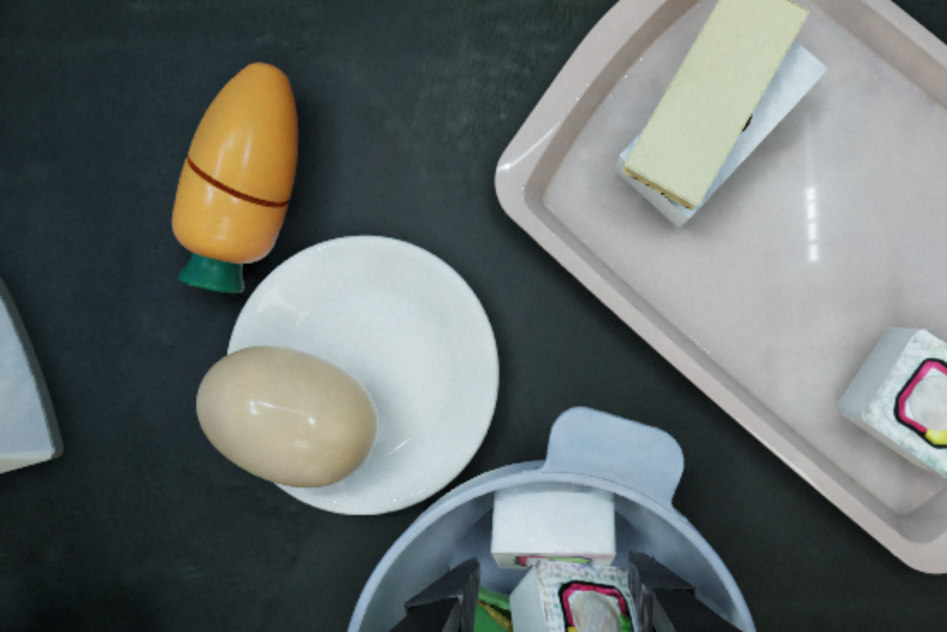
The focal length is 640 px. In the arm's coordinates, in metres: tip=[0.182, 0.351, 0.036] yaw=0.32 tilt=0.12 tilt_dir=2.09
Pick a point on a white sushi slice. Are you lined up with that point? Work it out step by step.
White sushi slice: pixel (935, 391)
Spot straight below the gripper: (554, 570)
Gap right in the image ≈ 0.126 m
Gap up in the image ≈ 0.057 m
Image right, in the arm's axes = (cos(yaw), sin(yaw)) = (cos(0.32), sin(0.32)) = (0.949, 0.315)
Image up, in the arm's axes = (-sin(yaw), cos(yaw)) = (-0.315, 0.949)
Move = gap right × image right + gap up × image up = 0.126 × (0.949, 0.315) + 0.057 × (-0.315, 0.949) = (0.102, 0.094) m
Goal = tip + move = (0.182, 0.351) + (0.102, 0.094) = (0.284, 0.445) m
Distance to move = √(0.102² + 0.094²) = 0.139 m
Lined up (within 0.02 m)? 0.139 ≥ 0.02, so no
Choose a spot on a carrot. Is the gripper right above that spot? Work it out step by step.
Carrot: pixel (241, 173)
Spot straight below the gripper: (554, 570)
Gap right in the image ≈ -0.103 m
Gap up in the image ≈ 0.130 m
Image right, in the arm's axes = (cos(yaw), sin(yaw)) = (cos(0.32), sin(0.32)) = (0.949, 0.315)
Image up, in the arm's axes = (-sin(yaw), cos(yaw)) = (-0.315, 0.949)
Move = gap right × image right + gap up × image up = -0.103 × (0.949, 0.315) + 0.130 × (-0.315, 0.949) = (-0.139, 0.091) m
Goal = tip + move = (0.182, 0.351) + (-0.139, 0.091) = (0.043, 0.442) m
Distance to move = √((-0.139)² + 0.091²) = 0.166 m
Lined up (within 0.02 m)? 0.166 ≥ 0.02, so no
